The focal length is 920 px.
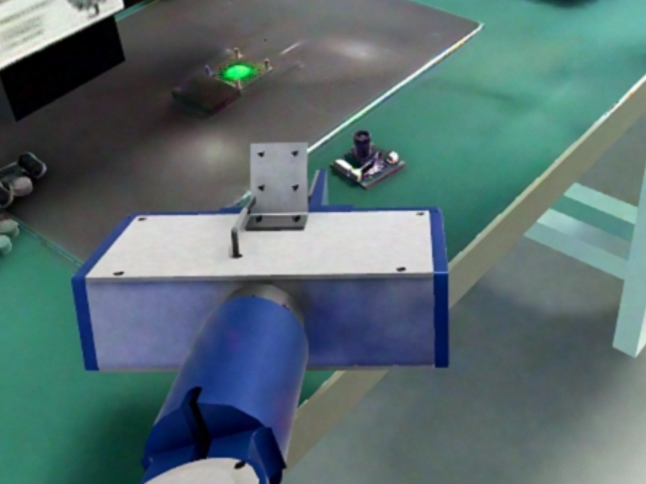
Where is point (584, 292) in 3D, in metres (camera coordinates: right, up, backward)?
(0.451, -0.088, -1.567)

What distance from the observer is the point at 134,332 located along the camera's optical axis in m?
0.39

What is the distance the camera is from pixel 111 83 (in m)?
0.75

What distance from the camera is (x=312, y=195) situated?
495 millimetres

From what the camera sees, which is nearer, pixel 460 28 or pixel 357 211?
pixel 357 211

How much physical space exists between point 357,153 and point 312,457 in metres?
0.83

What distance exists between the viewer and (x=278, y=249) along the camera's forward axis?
0.40m

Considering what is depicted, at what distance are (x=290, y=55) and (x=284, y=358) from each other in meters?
0.48

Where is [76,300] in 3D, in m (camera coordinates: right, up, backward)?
(-0.101, -0.024, -0.382)

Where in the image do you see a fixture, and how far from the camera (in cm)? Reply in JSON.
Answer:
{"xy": [205, 90], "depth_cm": 71.5}

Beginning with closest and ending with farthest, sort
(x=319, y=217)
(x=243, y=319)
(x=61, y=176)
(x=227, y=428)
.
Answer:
(x=227, y=428) < (x=243, y=319) < (x=319, y=217) < (x=61, y=176)

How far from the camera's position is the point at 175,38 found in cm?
79.7

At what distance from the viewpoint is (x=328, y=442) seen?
1.38m

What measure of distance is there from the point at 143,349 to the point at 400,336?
0.11 metres

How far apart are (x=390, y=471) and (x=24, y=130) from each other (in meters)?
0.82

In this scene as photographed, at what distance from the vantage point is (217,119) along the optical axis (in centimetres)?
69.6

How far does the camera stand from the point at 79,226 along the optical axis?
2.014 feet

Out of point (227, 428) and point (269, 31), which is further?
point (269, 31)
